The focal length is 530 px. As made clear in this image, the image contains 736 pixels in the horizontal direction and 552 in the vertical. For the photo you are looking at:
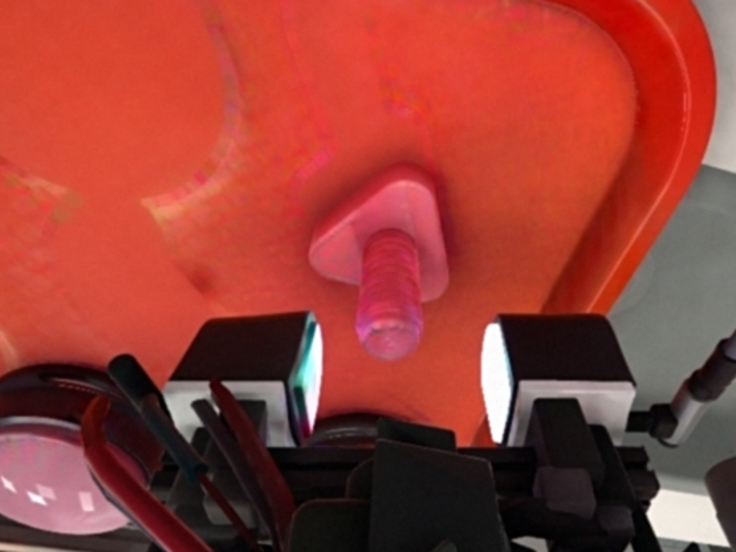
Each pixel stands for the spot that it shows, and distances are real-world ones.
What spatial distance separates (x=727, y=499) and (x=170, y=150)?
8.15 inches

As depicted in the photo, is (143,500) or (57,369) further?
(57,369)

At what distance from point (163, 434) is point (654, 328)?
11.19 inches

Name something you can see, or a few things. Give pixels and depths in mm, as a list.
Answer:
- pink toy bolt [389,227]: 170 mm

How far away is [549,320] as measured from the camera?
12.6 centimetres

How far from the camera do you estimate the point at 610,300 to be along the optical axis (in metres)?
0.18

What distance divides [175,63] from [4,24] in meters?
0.05

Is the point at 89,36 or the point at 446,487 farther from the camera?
the point at 89,36

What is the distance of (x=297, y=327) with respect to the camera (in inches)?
4.99

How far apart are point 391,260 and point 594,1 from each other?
0.289 feet

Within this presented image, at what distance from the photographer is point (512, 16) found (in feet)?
0.47

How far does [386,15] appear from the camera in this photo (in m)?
0.15

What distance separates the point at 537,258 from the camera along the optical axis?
0.627 ft

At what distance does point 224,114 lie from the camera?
6.55 inches

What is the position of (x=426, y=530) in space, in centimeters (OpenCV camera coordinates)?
(0.6, 2.7, 5.6)

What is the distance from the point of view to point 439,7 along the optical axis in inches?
5.65

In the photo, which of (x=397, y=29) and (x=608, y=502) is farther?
(x=397, y=29)

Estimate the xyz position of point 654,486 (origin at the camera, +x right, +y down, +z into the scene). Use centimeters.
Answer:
(5.5, 4.1, 9.7)
